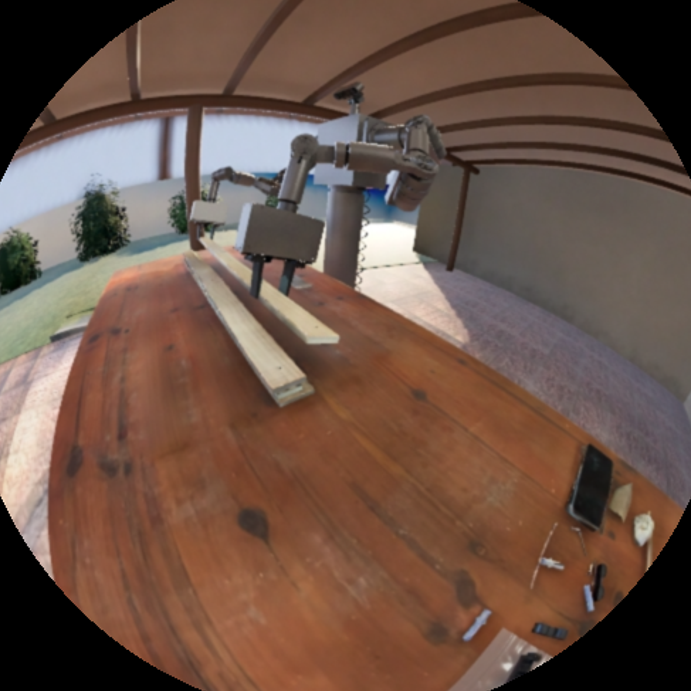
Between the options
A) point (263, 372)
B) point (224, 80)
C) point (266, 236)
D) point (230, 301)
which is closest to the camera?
point (263, 372)

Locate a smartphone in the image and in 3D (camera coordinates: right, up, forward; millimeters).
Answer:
[596,476], at (369, -196, 223)

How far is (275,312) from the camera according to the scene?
39.8cm

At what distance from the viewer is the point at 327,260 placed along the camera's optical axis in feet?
3.605

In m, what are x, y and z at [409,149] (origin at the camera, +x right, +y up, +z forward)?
(0.156, 0.477, 0.501)

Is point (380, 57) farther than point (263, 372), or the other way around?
point (380, 57)

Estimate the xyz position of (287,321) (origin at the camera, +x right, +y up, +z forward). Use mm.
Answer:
(-85, 35, 373)

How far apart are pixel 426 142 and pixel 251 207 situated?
19.40 inches

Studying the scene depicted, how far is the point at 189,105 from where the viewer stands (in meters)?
1.038

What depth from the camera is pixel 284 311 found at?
39.5 centimetres

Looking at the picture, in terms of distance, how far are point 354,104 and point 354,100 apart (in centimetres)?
2.1

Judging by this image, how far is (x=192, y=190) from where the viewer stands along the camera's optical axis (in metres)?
1.430

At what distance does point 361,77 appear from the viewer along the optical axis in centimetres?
117.4

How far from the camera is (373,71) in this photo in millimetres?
1090

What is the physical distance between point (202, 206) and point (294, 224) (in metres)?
0.748

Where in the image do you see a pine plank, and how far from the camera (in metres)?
(251, 331), 0.431 metres

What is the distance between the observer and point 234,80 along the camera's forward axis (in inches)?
38.09

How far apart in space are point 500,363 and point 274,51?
2.729 meters

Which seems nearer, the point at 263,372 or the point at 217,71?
the point at 263,372
